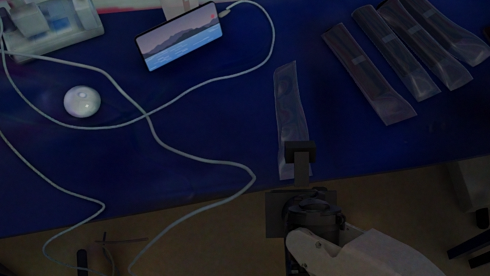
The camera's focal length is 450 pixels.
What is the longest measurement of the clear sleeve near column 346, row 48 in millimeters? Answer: Roughly 223mm
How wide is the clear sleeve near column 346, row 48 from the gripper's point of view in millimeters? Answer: Roughly 49mm
